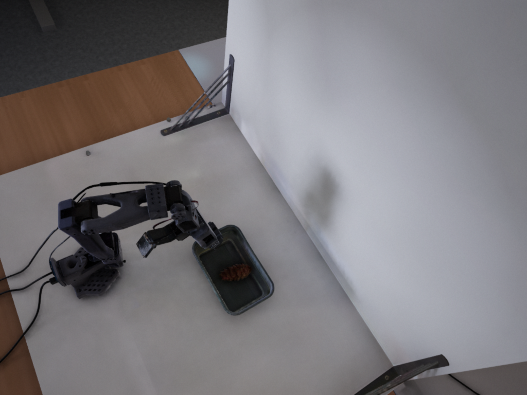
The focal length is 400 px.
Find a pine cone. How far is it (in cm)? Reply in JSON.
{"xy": [228, 274], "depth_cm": 80.9}
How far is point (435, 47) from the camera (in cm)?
43.7
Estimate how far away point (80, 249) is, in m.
0.81
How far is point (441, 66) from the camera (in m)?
0.44
